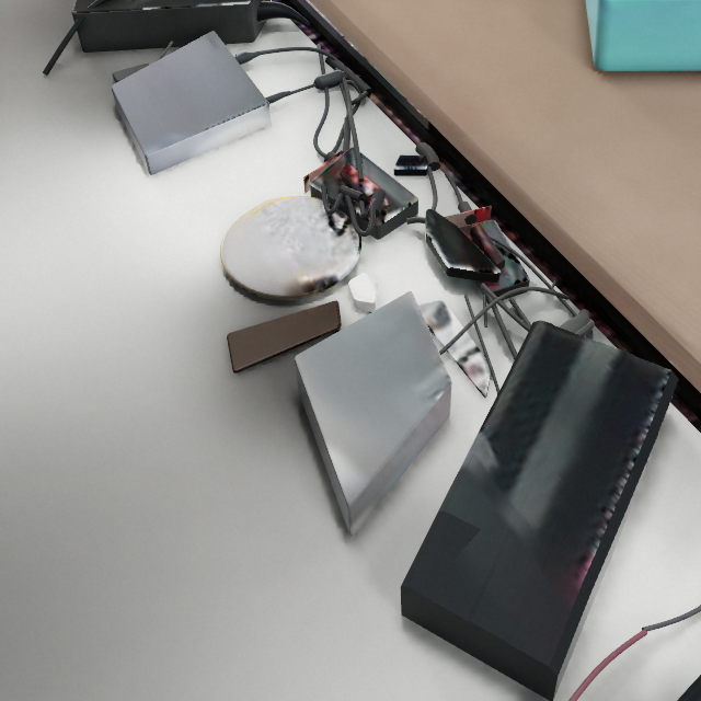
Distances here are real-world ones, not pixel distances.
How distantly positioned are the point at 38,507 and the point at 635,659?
484mm

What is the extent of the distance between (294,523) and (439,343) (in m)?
0.22

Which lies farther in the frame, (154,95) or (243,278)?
(154,95)

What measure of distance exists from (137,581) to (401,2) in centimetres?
75.1

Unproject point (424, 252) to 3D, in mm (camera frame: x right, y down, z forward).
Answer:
(71, -94, 1070)

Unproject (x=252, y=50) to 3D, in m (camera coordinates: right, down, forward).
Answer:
(-0.112, -0.343, 1.277)

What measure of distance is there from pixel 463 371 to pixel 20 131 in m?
0.57

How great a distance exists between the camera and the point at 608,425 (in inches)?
34.37

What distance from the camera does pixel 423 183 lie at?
1.13 metres

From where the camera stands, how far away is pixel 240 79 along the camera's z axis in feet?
3.93

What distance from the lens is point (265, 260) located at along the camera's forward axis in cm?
105.3

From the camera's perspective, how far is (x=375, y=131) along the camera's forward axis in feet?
3.87

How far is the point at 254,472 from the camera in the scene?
92.5 cm

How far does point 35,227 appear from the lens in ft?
3.66

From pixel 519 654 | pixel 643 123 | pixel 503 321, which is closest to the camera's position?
pixel 519 654

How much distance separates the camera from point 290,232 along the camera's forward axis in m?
1.07

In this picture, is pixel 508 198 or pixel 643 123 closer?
pixel 508 198

